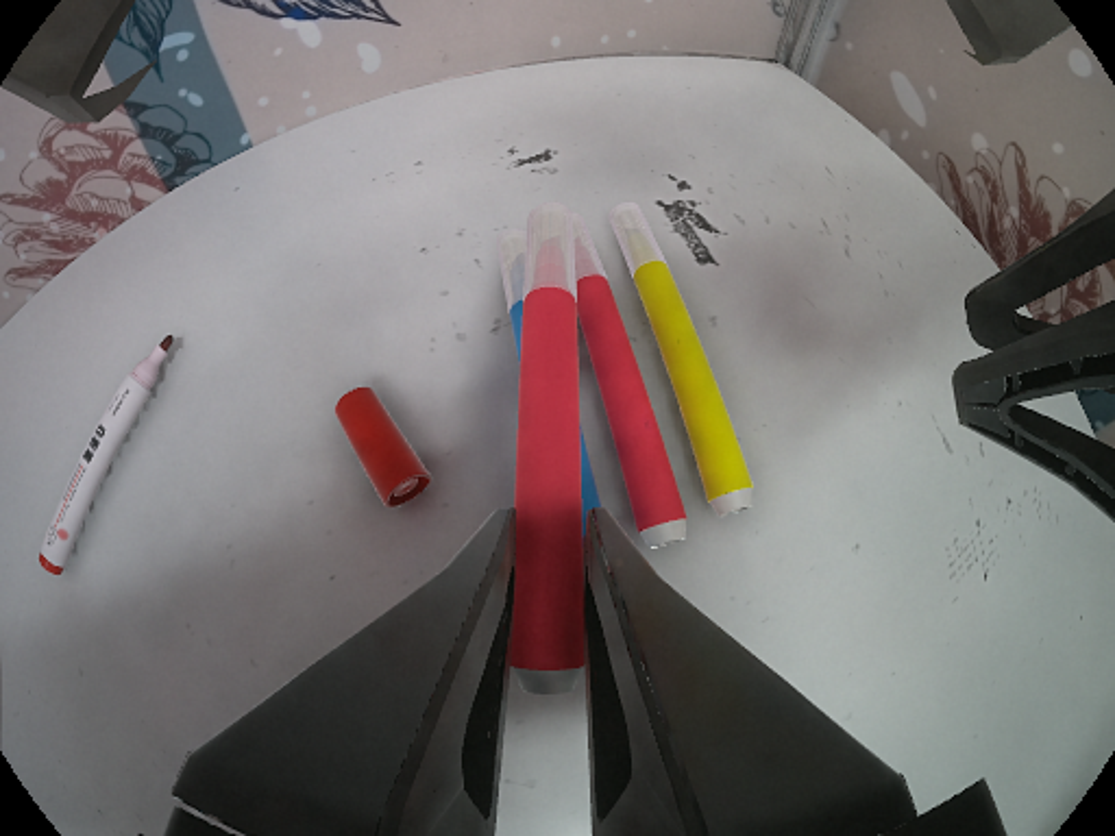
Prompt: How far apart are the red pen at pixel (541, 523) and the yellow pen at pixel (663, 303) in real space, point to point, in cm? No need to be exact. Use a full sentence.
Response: The distance of the red pen at pixel (541, 523) from the yellow pen at pixel (663, 303) is about 10 cm.

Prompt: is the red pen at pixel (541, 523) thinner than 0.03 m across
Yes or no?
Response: Yes.

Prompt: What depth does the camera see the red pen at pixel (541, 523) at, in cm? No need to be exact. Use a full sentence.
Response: From the viewpoint of this photo, the red pen at pixel (541, 523) is 9 cm away.

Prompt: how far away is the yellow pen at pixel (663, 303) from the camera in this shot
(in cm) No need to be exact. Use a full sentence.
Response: The yellow pen at pixel (663, 303) appears at a camera distance of 16 cm.

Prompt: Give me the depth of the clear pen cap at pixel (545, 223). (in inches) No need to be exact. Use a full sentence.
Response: The distance between the lens and the clear pen cap at pixel (545, 223) is 5 in.

